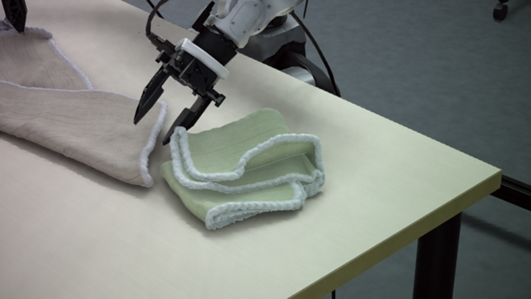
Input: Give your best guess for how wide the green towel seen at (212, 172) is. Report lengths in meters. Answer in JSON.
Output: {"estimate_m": 0.18}
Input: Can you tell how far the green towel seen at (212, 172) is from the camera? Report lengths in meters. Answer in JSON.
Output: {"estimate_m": 1.28}
